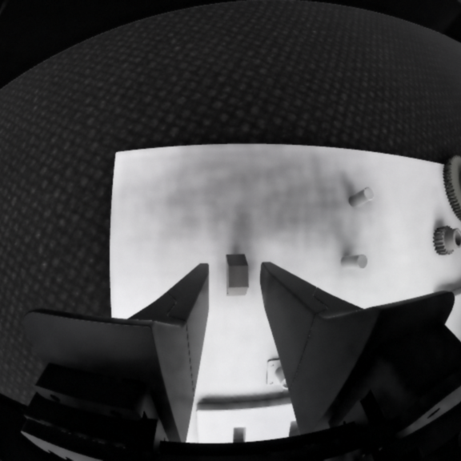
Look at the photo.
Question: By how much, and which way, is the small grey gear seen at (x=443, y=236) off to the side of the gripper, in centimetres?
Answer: Right by 16.5 centimetres

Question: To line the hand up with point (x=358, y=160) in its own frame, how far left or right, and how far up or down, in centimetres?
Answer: Right by 9.1 centimetres, then up by 5.4 centimetres

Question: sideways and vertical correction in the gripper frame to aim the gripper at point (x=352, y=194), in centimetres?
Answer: Right by 8.1 centimetres, then up by 3.2 centimetres

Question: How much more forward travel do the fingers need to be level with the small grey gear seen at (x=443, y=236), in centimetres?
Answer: 1.7 centimetres

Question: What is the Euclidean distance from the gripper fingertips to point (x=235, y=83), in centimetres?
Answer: 13.9 centimetres

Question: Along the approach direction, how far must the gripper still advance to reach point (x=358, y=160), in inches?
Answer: 2.1 inches

